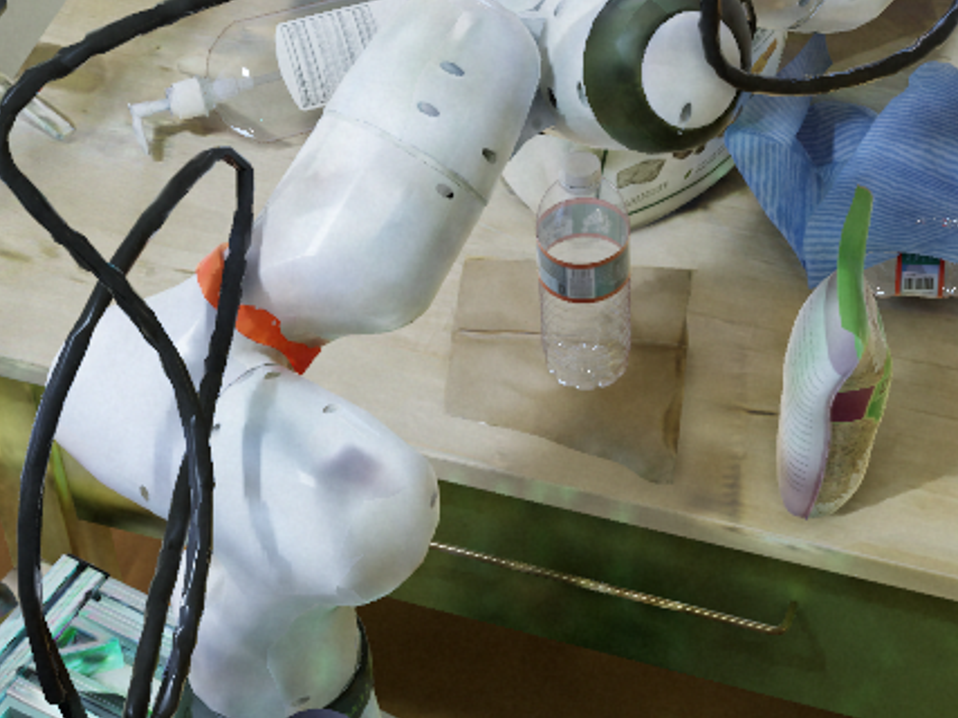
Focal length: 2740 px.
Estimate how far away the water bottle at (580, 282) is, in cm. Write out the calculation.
Actual size ~ 6.3 cm
Edges: (539, 282), (629, 282)
Apparent size = 629 - 539 = 90 px
Distance from the camera = focal length * actual size / apparent size = 2740 * 6.3 / 90 = 191.8 cm
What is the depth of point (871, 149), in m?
2.042
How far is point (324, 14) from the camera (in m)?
2.128
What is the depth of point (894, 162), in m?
2.040
